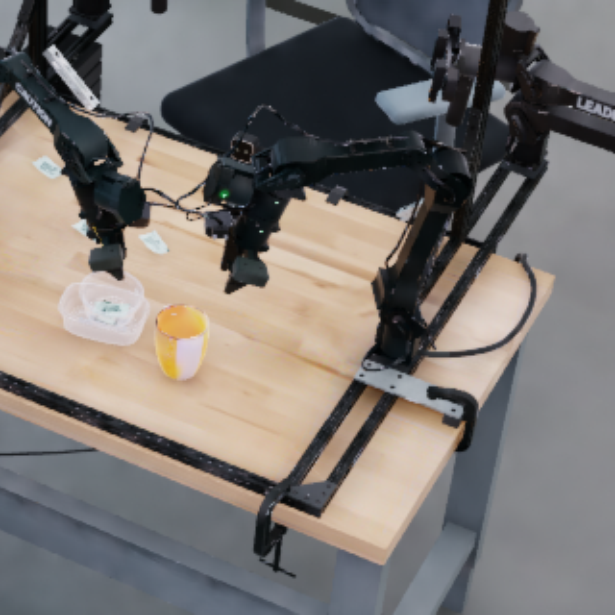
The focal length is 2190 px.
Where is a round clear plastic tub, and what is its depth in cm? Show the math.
Location: (87, 291)
Opposite edges: (80, 298), (144, 298)
Apparent size = 144 - 80 = 64 px
True size ≈ 10.7 cm
Depth = focal length * true size / apparent size = 2190 * 10.7 / 64 = 366.1 cm
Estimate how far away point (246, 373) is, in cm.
361.3
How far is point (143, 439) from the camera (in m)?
3.465
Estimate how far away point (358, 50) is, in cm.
490.6
